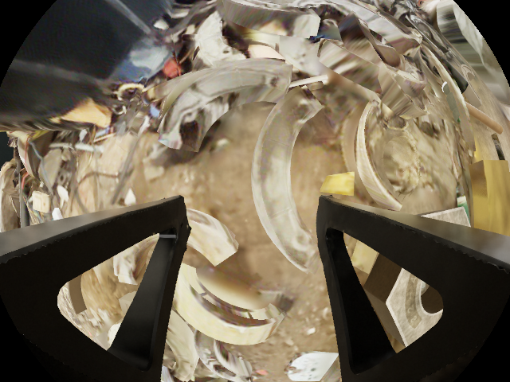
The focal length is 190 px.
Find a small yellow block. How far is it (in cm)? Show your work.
Pixel: (336, 184)
Opposite edges: (336, 194), (337, 174)
Apparent size = sqrt((337 - 336)^2 + (194 - 174)^2) = 20 px
Actual size ≈ 1.7 cm
Depth = focal length * actual size / apparent size = 190 * 1.7 / 20 = 16.1 cm
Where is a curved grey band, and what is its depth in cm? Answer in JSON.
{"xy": [271, 22], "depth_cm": 11.6}
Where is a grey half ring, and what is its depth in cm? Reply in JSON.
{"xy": [293, 231], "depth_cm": 13.6}
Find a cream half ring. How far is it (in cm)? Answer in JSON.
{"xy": [242, 321], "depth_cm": 10.7}
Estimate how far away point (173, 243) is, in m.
0.06
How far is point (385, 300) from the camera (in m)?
0.11
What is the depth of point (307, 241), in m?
0.14
